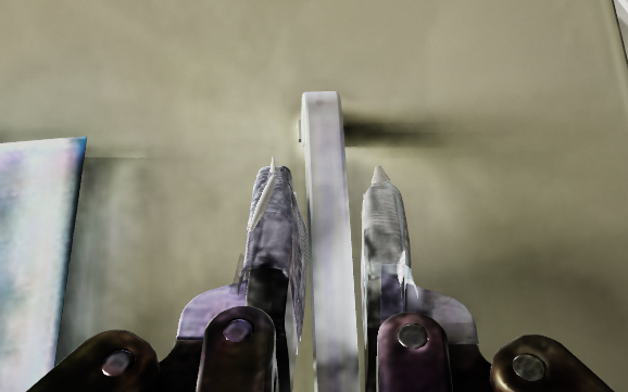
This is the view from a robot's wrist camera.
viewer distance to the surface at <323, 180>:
143 millimetres.
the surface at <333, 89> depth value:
185 millimetres.
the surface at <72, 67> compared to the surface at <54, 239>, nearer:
The surface at <54, 239>.
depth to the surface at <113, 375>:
104 millimetres.
